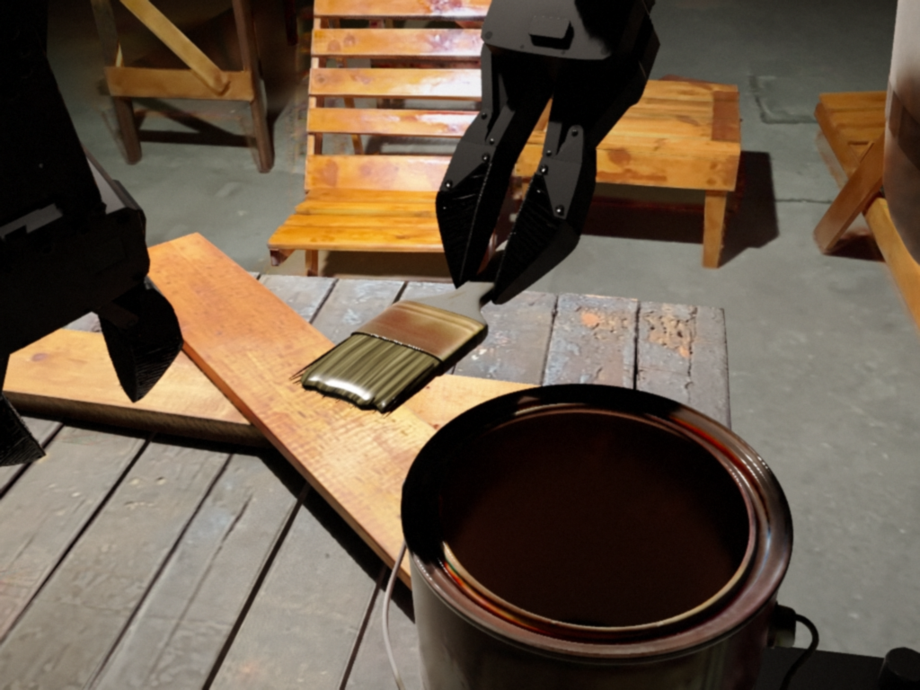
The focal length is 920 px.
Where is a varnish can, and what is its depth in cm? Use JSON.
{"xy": [646, 529], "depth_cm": 51.8}
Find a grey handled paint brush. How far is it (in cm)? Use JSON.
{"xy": [379, 377], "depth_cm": 40.0}
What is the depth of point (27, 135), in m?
0.24
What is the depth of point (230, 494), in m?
0.71
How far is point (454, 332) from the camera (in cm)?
43.2
